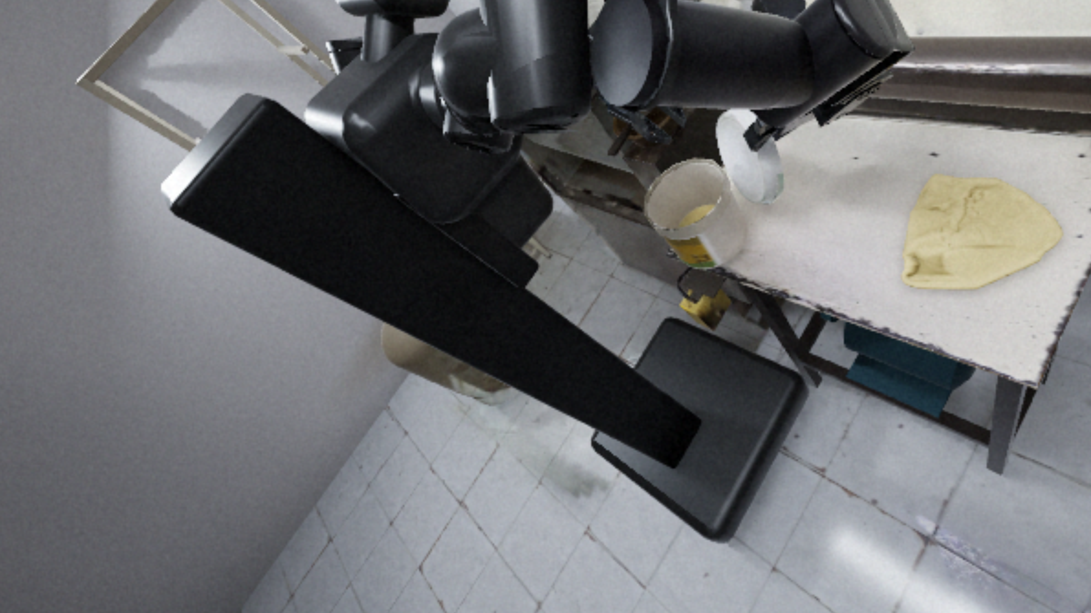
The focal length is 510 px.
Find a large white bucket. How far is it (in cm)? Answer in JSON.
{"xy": [659, 202], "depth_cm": 96.0}
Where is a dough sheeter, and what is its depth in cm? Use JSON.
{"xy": [939, 88], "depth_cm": 75.6}
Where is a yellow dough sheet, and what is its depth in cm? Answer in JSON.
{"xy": [983, 233], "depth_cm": 72.9}
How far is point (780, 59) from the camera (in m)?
0.407
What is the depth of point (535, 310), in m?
1.003
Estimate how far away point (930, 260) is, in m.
0.756
